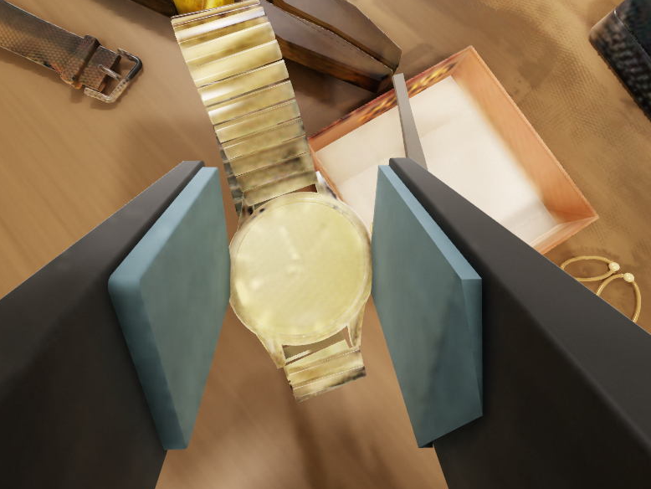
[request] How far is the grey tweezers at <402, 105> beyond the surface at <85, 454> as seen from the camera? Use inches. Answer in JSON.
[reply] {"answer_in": 4.3}
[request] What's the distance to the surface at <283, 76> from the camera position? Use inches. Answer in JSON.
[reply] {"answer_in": 2.5}
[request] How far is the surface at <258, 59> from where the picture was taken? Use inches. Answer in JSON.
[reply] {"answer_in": 2.4}
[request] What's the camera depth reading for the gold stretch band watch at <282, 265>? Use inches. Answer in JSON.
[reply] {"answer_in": 2.9}
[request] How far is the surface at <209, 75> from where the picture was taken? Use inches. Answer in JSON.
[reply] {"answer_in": 2.4}
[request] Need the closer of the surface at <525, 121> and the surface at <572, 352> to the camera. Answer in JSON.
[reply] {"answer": "surface at <572, 352>"}
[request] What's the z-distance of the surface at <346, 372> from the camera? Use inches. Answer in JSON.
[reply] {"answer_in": 3.1}
